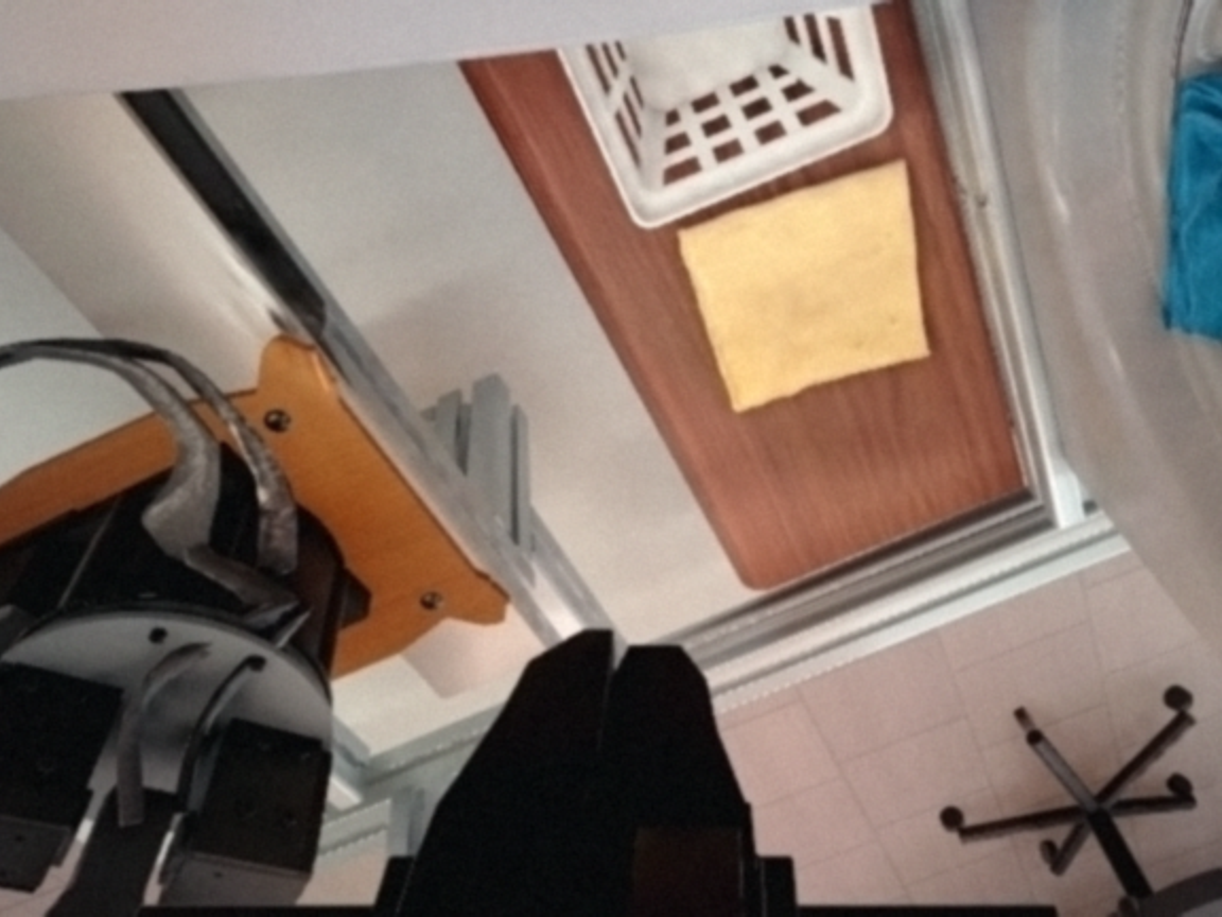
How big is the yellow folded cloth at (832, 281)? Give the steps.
Physical size ≈ 10.1 cm
Edge pixels: (704, 320), (916, 256)
Apparent size = √((916 − 704)² + (320 − 256)²) = 221 px
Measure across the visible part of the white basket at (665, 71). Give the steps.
Physical size ≈ 10.6 cm
Edge pixels: (596, 140), (886, 77)
Apparent size = √((886 − 596)² + (140 − 77)²) = 297 px
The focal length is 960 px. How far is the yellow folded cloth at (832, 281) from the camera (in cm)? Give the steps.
Distance from the camera = focal length × physical size ÷ apparent size = 960 × 10.1 ÷ 221 = 43.9 cm
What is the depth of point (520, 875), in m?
0.094
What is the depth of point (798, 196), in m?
0.417
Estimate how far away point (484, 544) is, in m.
0.414
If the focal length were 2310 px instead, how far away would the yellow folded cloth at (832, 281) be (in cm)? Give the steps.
Distance from the camera = focal length × physical size ÷ apparent size = 2310 × 10.1 ÷ 221 = 105.6 cm
